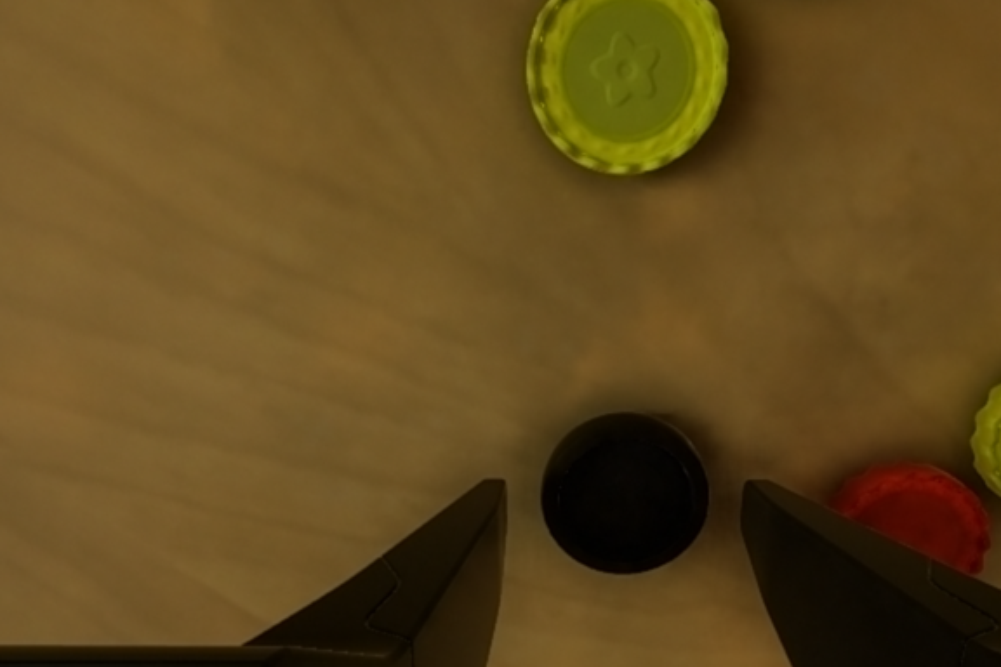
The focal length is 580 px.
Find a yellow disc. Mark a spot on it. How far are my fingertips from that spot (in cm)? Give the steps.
Where the fingertips would meet: at (624, 507), depth ≈ 10.8 cm
Yellow disc: at (643, 91), depth ≈ 9.4 cm
Ahead = object depth - fingertip depth = 9.4 - 10.8 = -1.4 cm
Right of the fingertips ≈ 0.2 cm
Down from the fingertips ≈ -7.1 cm
Distance = sqrt(ahead^2 + right^2 + down^2) = sqrt((-1.4)^2 + 0.2^2 + (-7.1)^2) = 7.2 cm
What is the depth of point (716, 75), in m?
0.093
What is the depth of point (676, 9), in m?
0.091
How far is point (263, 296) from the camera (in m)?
0.107
